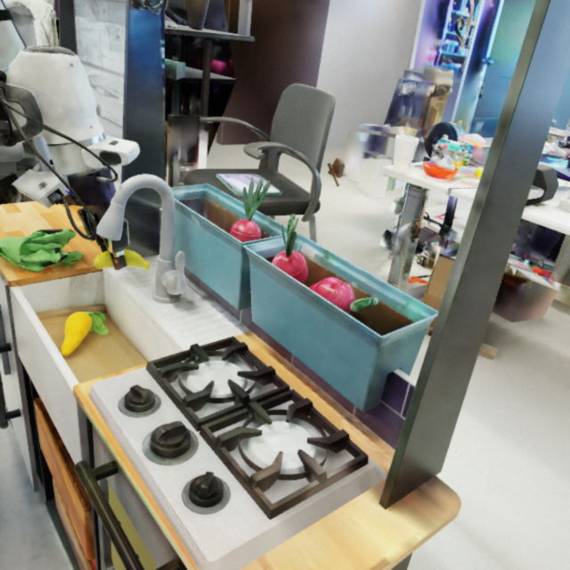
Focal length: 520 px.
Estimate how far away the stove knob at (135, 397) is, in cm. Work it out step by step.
Real size: about 3.7 cm
Endpoints: (125, 394), (154, 405)
Apparent size = sqrt((154 - 125)^2 + (405 - 394)^2) = 31 px
Distance from the camera = focal length * real size / apparent size = 520 * 3.7 / 31 = 62.1 cm
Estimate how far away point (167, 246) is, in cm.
84.5
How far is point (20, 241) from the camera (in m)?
0.92
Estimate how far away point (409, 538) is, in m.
0.52
